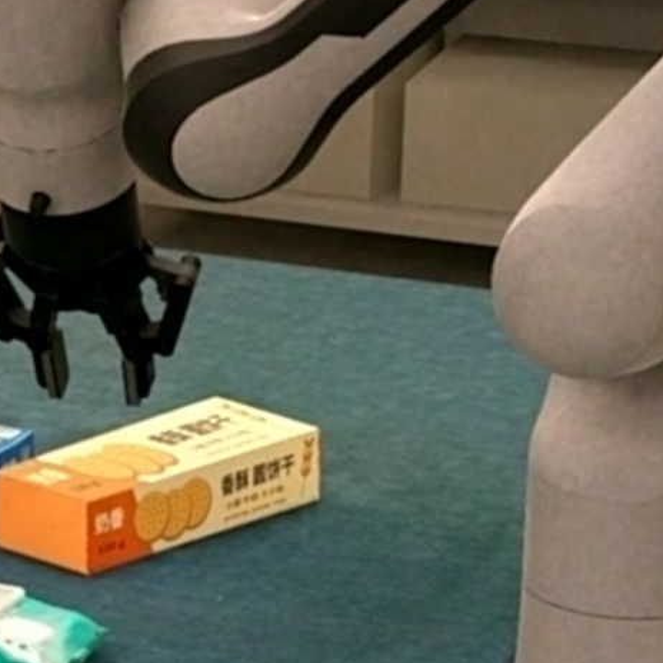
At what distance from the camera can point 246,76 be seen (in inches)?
92.52

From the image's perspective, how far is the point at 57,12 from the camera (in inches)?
94.69

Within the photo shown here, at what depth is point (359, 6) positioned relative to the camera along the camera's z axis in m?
2.339

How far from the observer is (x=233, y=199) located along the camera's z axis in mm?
2392

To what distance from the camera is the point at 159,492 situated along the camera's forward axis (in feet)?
9.922

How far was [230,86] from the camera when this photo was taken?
2.351 m

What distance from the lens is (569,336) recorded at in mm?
2388

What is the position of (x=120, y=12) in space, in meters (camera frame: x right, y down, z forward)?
(-0.110, -0.166, 2.442)

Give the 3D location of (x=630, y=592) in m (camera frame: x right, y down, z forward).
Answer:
(0.159, 0.139, 2.494)

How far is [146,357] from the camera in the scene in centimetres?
260.9

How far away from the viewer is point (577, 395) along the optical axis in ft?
8.296

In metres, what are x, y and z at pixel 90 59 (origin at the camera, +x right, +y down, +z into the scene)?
(-0.125, -0.141, 2.433)
